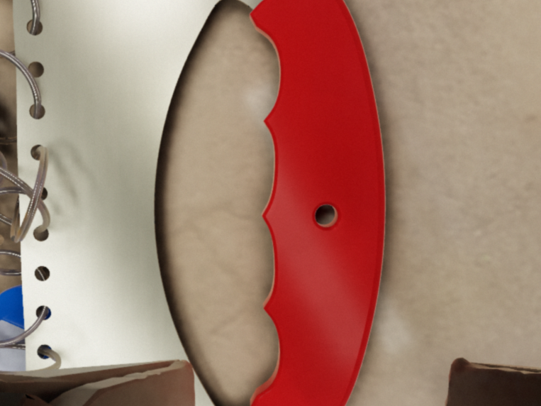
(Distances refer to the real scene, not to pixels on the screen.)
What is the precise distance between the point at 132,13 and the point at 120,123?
26 mm

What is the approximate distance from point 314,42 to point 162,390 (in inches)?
3.65

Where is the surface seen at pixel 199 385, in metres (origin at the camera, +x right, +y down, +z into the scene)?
(-0.018, 0.046, 0.147)

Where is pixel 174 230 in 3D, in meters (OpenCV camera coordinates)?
(-0.025, 0.007, 0.150)

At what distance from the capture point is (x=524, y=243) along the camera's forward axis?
0.492 ft

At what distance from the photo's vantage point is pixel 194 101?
0.481 feet

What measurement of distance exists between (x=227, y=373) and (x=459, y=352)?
60mm

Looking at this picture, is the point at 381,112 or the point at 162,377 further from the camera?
the point at 381,112

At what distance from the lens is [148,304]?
0.145 m

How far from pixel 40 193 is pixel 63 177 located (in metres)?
0.015

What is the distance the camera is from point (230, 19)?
145 millimetres

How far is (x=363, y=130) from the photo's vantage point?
0.460 feet

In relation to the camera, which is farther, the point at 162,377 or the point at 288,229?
the point at 288,229

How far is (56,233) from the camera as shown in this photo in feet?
0.467

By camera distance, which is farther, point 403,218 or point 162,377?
point 403,218

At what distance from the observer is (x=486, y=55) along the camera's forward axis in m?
0.145

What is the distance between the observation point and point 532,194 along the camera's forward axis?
0.149 meters
